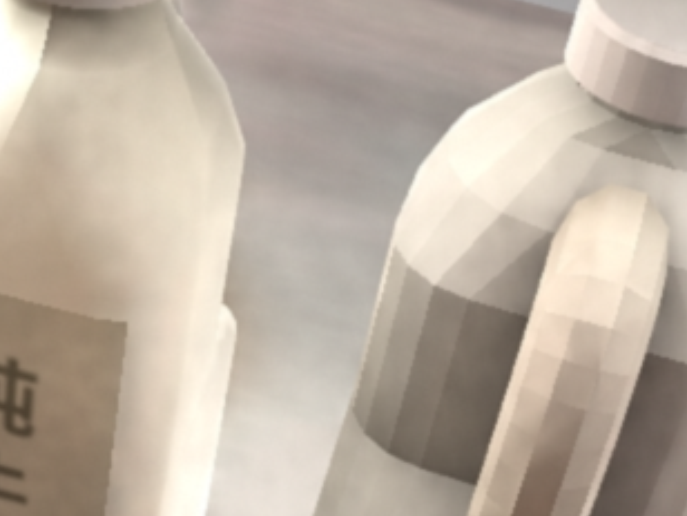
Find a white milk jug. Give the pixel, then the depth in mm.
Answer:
[552, 378], 345 mm

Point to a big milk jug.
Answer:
(65, 166)

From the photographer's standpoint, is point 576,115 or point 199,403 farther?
point 199,403

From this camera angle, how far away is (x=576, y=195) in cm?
36.2

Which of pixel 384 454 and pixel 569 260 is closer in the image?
pixel 569 260

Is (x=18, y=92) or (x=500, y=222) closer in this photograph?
(x=18, y=92)

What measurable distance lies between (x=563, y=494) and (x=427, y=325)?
0.163 feet

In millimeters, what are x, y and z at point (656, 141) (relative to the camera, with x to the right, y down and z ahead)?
(65, -24, 358)

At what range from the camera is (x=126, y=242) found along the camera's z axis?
317mm

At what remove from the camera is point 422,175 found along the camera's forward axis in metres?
0.390

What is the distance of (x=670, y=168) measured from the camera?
14.16 inches

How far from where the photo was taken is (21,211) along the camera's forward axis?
0.313 metres

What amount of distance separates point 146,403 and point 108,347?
0.021 metres

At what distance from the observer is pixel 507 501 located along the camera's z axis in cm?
35.8

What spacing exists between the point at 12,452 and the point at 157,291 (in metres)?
0.052

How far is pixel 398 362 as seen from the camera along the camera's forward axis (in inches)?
15.27

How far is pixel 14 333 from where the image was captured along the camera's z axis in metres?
0.326

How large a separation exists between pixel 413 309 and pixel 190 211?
72mm

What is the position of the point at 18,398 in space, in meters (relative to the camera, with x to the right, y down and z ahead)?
(-0.065, 0.028, 0.336)
